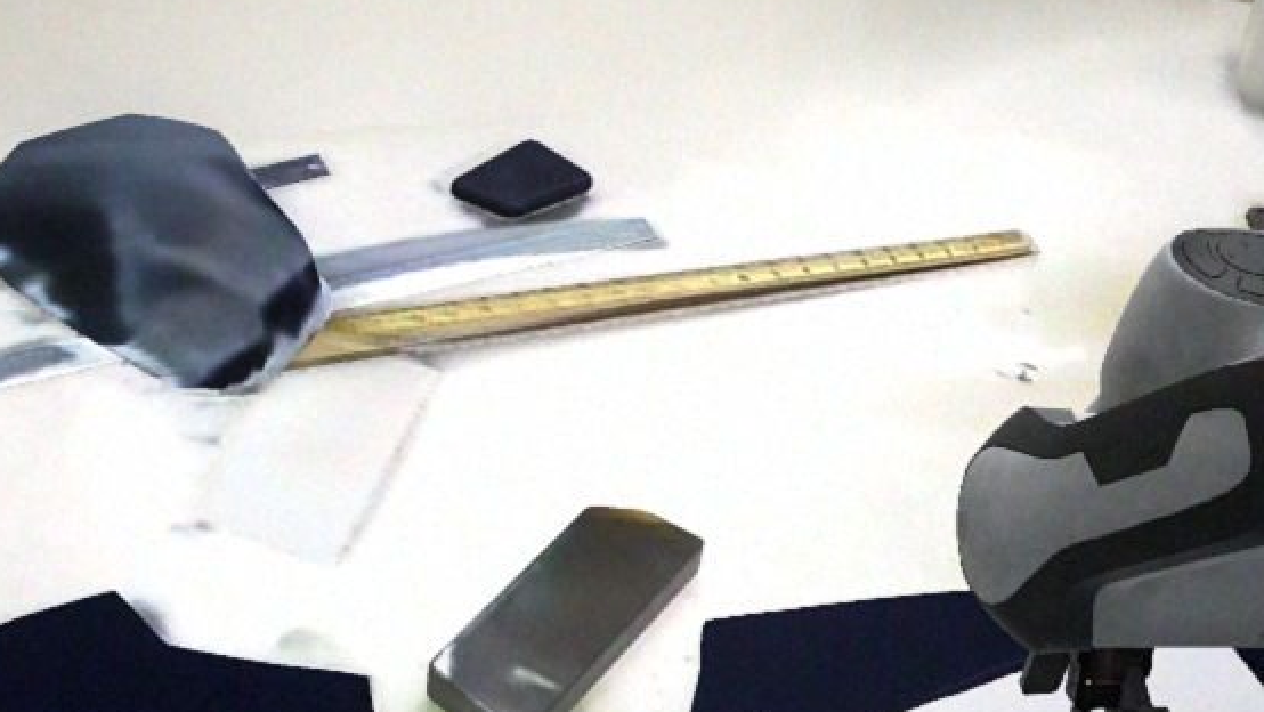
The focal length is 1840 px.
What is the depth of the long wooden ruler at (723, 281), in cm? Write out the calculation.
Physical size ≈ 59.2 cm
Edge pixels: (308, 344), (1028, 236)
Size in the image = √((1028 - 308)² + (344 - 236)²) = 728 px
Distance = focal length · physical size / size in the image = 1840 · 59.2 / 728 = 149.6 cm
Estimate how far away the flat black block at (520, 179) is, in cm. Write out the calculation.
Physical size ≈ 9.5 cm
Edge pixels: (465, 200), (570, 161)
Size in the image = √((570 - 465)² + (200 - 161)²) = 112 px
Distance = focal length · physical size / size in the image = 1840 · 9.5 / 112 = 156.1 cm
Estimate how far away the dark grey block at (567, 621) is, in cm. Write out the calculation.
Physical size ≈ 8.1 cm
Edge pixels: (517, 575), (613, 663)
Size in the image = √((613 - 517)² + (663 - 575)²) = 130 px
Distance = focal length · physical size / size in the image = 1840 · 8.1 / 130 = 114.6 cm
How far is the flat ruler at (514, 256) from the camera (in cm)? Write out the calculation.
Physical size ≈ 26.4 cm
Edge pixels: (333, 297), (649, 227)
Size in the image = √((649 - 333)² + (297 - 227)²) = 324 px
Distance = focal length · physical size / size in the image = 1840 · 26.4 / 324 = 149.9 cm
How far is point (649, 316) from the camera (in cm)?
140.4
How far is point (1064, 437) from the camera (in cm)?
71.5
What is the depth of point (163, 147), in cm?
134.1
